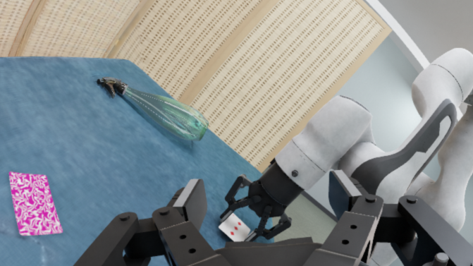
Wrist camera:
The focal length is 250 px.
Which side would I find the pink patterned rectangle seen at (37, 200) on relative to my fingers, left or right? Format: JSON
=> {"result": "left"}
Where's point (376, 192) relative to the claw, left or right? Format: JSON
=> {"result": "right"}
Left or right: which way must the jaws travel to line up with point (69, 190)? Format: JSON
=> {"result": "left"}
How far apart are the jaw tips and point (53, 104)? Answer in centimetres. Format: JSON
=> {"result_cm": 43.9}
